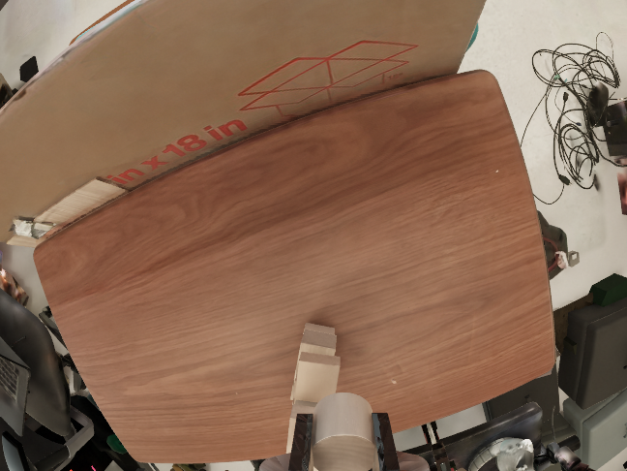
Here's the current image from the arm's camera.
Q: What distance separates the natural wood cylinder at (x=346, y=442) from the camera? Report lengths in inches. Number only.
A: 4.3
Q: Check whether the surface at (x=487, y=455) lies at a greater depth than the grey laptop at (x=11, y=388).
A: nope
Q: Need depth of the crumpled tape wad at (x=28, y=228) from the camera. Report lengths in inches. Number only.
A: 11.6
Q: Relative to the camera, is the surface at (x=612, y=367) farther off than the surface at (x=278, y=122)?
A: yep
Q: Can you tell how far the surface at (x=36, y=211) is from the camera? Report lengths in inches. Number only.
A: 11.3
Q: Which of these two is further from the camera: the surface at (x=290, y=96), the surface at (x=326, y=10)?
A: surface at (x=290, y=96)
